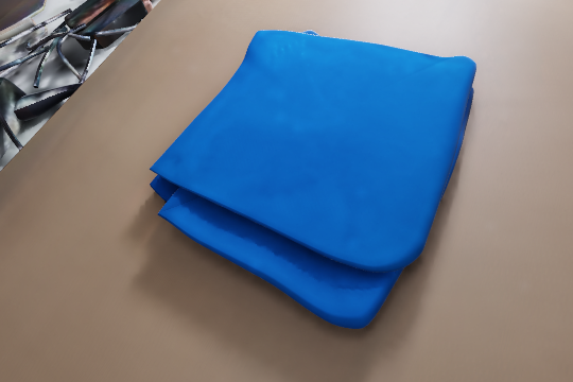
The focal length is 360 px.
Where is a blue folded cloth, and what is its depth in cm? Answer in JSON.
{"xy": [290, 167], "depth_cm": 24.2}
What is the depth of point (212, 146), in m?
0.262
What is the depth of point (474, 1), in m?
0.326
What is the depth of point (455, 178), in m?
0.246
